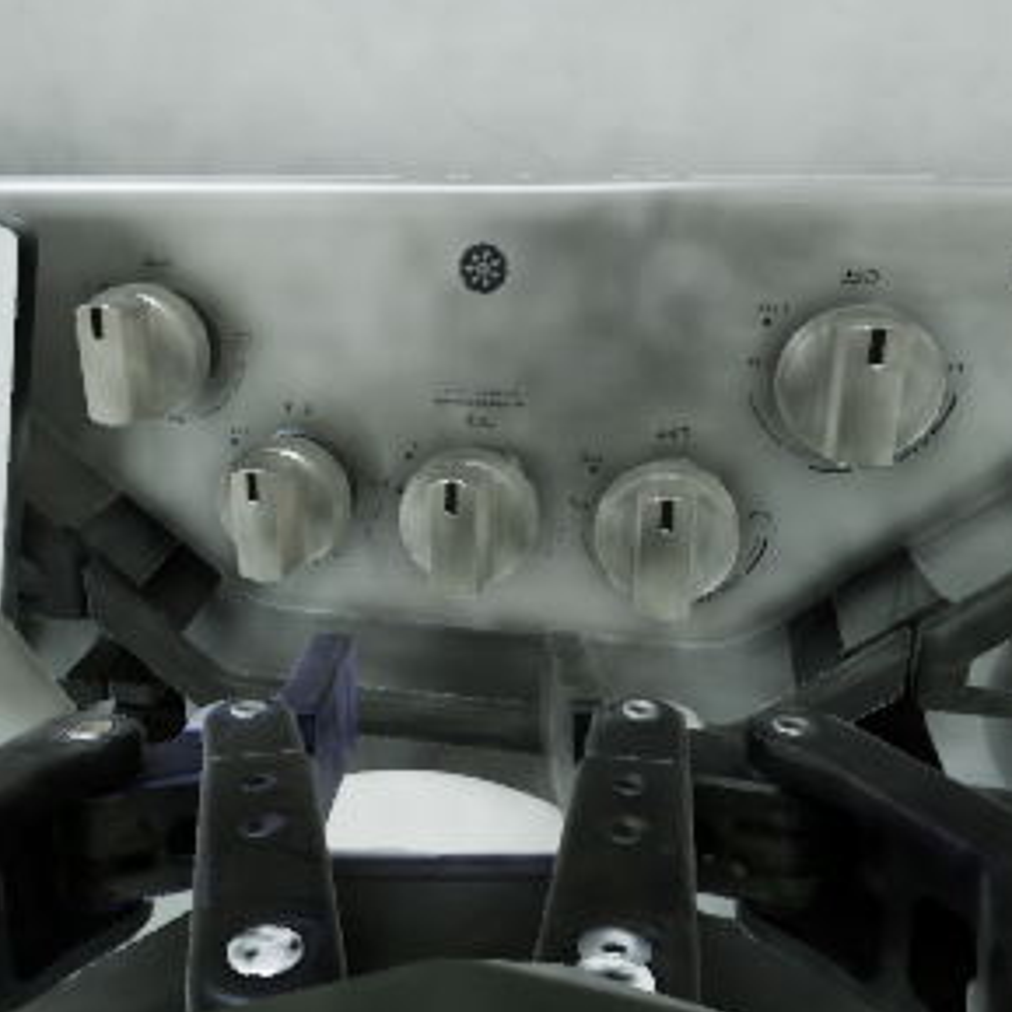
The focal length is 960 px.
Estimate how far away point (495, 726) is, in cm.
31.6
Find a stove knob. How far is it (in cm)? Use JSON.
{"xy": [456, 516], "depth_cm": 28.2}
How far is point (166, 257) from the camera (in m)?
0.32
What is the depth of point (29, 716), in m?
0.20
